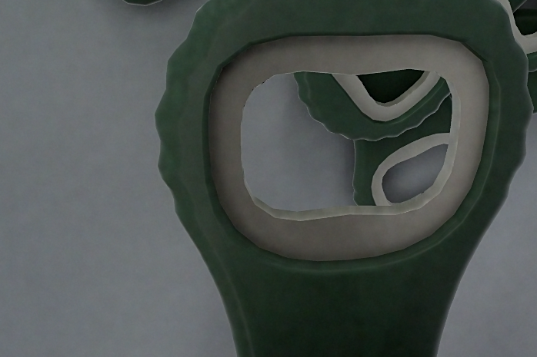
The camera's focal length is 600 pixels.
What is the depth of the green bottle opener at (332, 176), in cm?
7.3
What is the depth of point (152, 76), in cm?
15.6
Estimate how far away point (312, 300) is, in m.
0.076
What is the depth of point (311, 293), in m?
0.076
